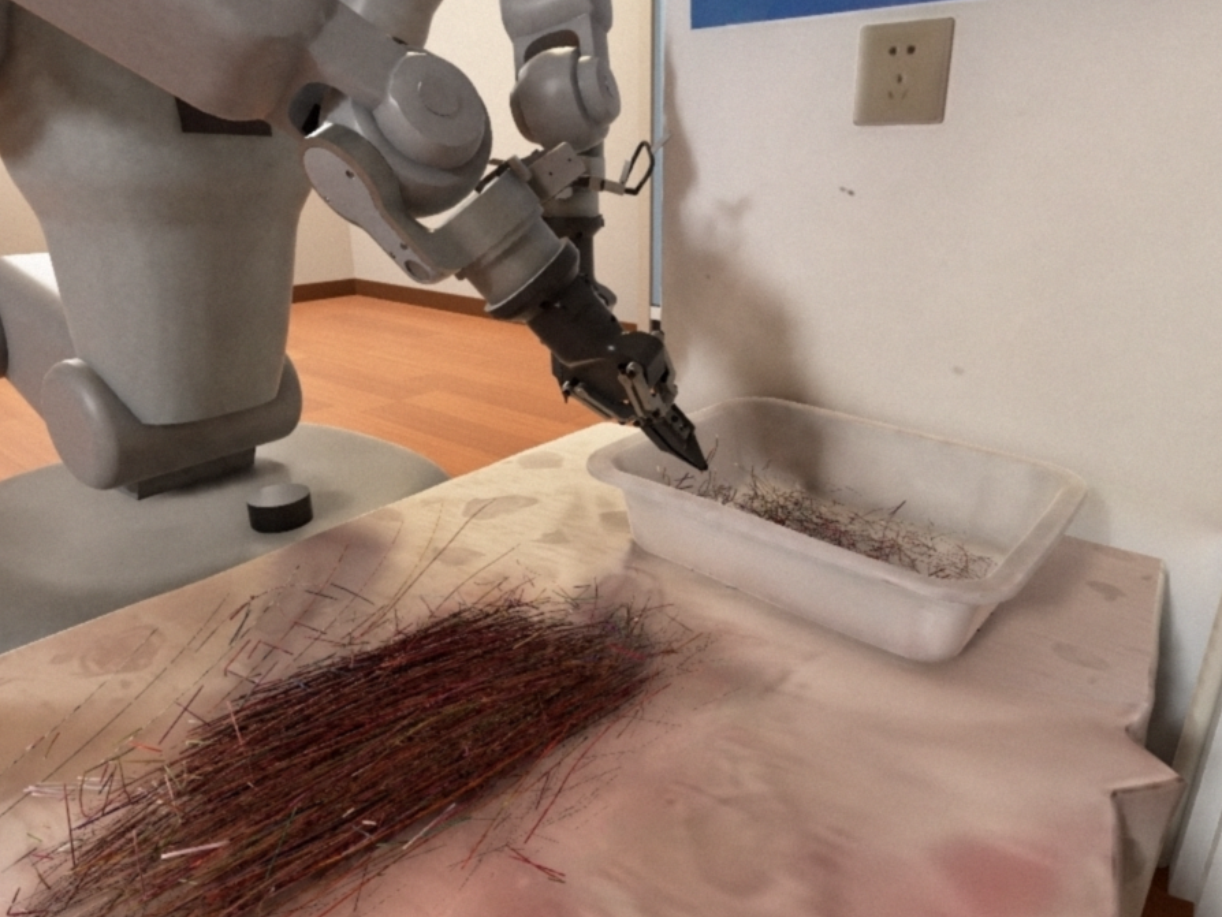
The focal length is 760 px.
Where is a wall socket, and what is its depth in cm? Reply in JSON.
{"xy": [904, 86], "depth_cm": 70.3}
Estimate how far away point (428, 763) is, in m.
0.395
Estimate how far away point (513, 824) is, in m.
0.391
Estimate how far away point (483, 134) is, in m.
0.444
